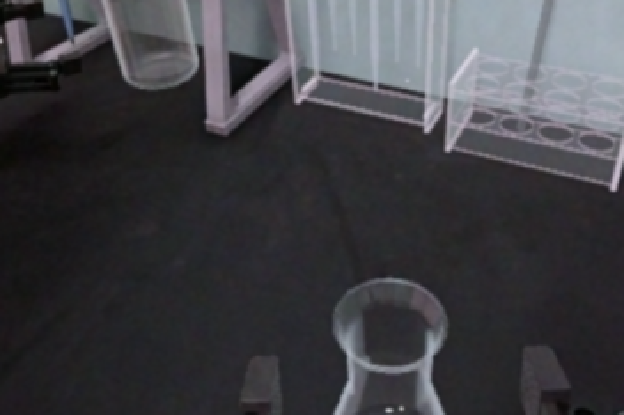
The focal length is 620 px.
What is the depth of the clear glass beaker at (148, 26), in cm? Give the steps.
Real size ≈ 8.6 cm
Opposite edges: (111, 36), (189, 16)
Size in the image = √((189 − 111)² + (36 − 16)²) = 81 px
Depth = focal length × real size ÷ size in the image = 620 × 8.6 ÷ 81 = 65.8 cm
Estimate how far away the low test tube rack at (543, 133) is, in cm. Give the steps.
Real size ≈ 9.8 cm
Opposite edges: (526, 166), (550, 66)
Size in the image = √((550 − 526)² + (166 − 66)²) = 103 px
Depth = focal length × real size ÷ size in the image = 620 × 9.8 ÷ 103 = 59.0 cm
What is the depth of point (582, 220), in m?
0.507
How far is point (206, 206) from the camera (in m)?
0.537
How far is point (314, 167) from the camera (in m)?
0.578
